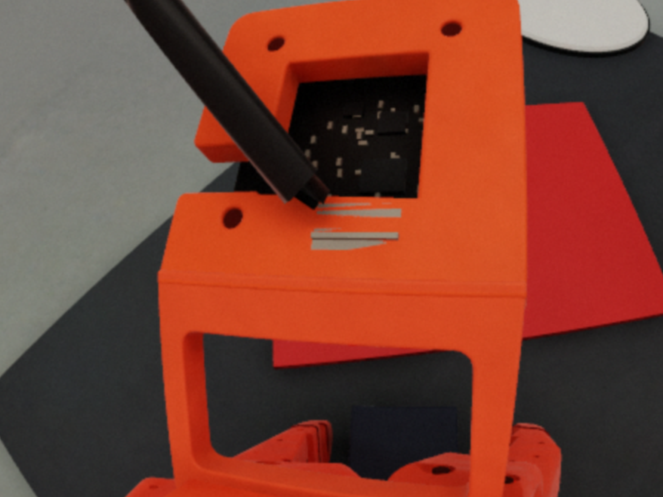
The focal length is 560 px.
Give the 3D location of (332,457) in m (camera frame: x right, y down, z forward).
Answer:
(-0.001, 0.068, 0.173)

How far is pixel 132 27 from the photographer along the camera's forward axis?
1.141ft

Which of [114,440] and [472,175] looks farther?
[114,440]

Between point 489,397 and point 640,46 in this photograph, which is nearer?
point 489,397

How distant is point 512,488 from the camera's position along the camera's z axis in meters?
0.07

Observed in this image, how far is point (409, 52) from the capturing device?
0.07 metres

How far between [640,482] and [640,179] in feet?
0.44

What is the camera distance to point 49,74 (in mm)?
330

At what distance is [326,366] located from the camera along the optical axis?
0.628 ft

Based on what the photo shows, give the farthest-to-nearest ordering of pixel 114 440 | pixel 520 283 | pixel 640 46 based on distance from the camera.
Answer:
pixel 640 46, pixel 114 440, pixel 520 283

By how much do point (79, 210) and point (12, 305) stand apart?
0.06 meters

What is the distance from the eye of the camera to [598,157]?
225 millimetres

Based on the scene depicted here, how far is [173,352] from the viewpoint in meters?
0.07

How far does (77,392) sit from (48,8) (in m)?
0.35

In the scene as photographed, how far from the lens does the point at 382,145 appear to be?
75mm

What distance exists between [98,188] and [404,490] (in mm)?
241

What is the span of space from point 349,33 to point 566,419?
0.15 m

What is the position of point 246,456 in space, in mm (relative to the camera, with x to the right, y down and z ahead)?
(-20, 47, 120)

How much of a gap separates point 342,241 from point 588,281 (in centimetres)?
16.1

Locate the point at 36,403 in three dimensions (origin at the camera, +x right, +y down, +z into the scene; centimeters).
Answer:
(-11.8, 6.1, 19.5)

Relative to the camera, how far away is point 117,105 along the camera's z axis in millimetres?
297

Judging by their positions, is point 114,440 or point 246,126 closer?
point 246,126

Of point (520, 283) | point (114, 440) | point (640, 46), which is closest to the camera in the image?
point (520, 283)
